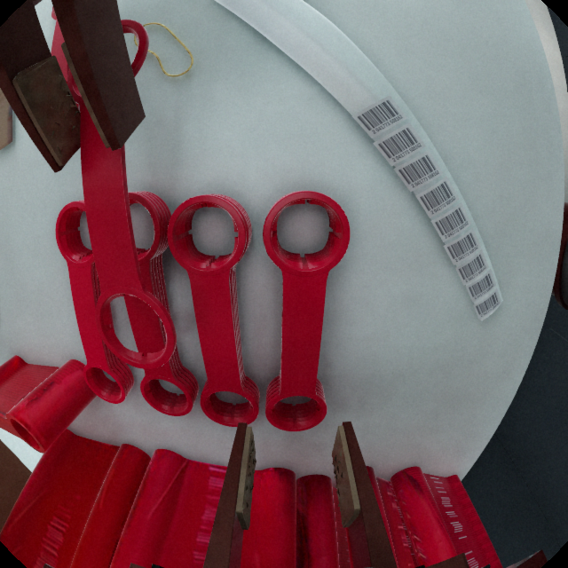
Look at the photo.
The horizontal offset in the image from the tool tip to the white barcode label strip at (302, 40) is 0.2 in right.
The side-to-side move that centers the gripper on the spot at (263, 480) is 1.0 in left.
In the wrist view, the vertical jog that puts the tool tip in line with the white barcode label strip at (302, 40) is 7.2 in up.
The sideways and vertical offset from the gripper's axis to the barcode sticker at (392, 149) is 2.0 in right and 4.8 in up.
